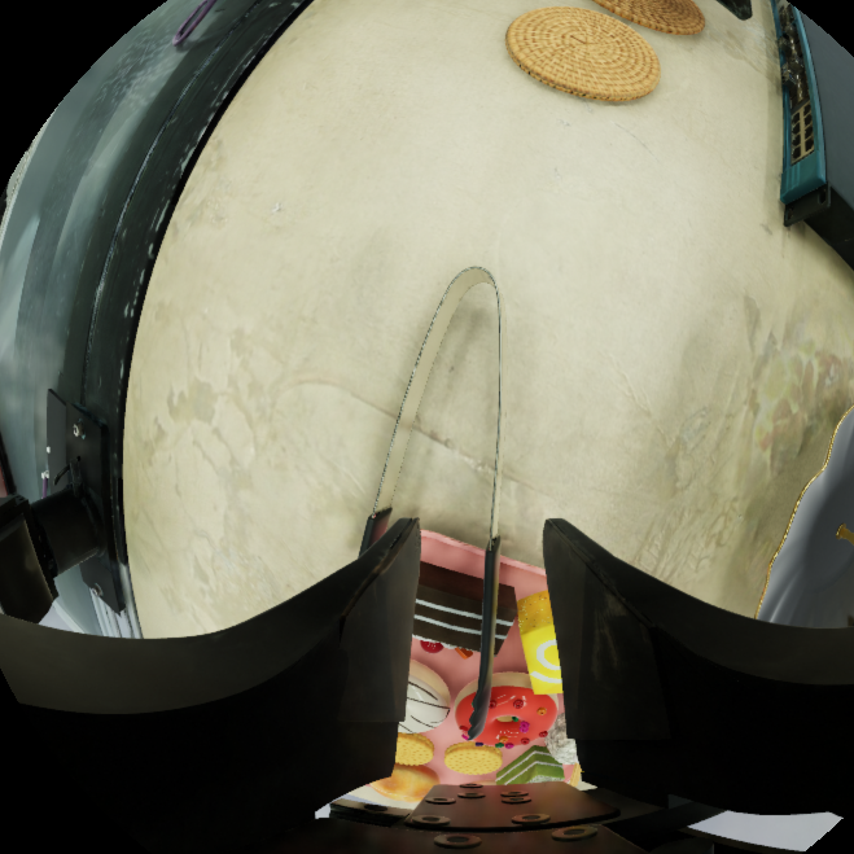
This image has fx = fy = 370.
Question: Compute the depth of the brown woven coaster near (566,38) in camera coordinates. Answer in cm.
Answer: About 12.5 centimetres

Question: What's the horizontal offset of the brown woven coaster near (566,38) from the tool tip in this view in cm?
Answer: Right by 5.2 centimetres

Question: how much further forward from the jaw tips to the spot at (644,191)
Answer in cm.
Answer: About 13.9 centimetres

